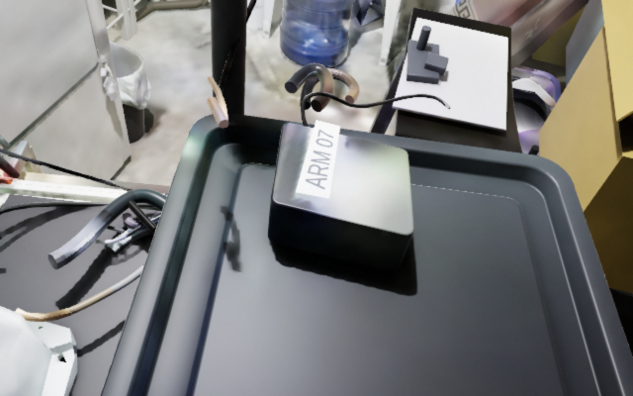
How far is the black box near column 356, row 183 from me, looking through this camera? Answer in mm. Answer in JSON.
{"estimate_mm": 461}
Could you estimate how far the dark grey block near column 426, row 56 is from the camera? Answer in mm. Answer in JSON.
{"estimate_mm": 1049}
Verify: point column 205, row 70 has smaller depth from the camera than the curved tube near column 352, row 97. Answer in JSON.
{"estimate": false}
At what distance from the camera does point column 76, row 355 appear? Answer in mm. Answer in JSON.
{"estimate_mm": 493}
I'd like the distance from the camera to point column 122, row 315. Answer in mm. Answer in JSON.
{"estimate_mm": 529}
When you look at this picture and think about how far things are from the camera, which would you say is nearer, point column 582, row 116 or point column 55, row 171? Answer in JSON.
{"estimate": "point column 582, row 116"}
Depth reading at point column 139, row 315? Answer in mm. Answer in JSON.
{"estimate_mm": 402}
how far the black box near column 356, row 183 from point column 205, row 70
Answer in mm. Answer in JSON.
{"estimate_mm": 1765}
